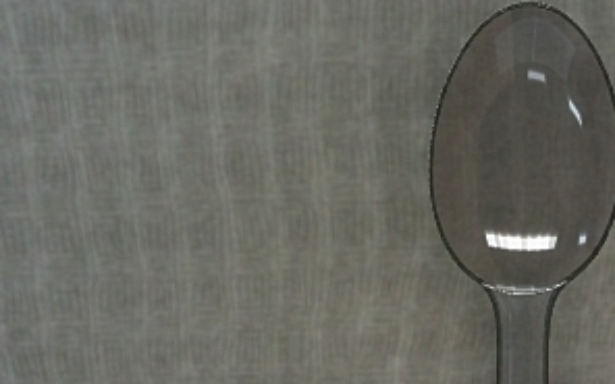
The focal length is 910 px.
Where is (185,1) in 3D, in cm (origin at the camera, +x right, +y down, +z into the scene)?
(-1.8, -2.9, 14.5)

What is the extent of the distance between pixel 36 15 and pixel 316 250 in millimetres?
57

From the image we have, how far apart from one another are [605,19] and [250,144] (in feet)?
0.196

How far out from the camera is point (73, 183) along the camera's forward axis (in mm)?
157

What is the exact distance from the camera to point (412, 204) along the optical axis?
0.150m

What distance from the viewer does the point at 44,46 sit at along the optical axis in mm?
150

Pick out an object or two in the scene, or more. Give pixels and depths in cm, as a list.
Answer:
- clear spoon (501, 117): 13.9 cm

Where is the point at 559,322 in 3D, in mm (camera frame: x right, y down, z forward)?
(43, 23, 152)

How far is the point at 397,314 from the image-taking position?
15.6cm

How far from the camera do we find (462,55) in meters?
0.130

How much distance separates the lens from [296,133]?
149mm

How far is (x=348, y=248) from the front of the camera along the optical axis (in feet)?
0.504

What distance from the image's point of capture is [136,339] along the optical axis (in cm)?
16.4
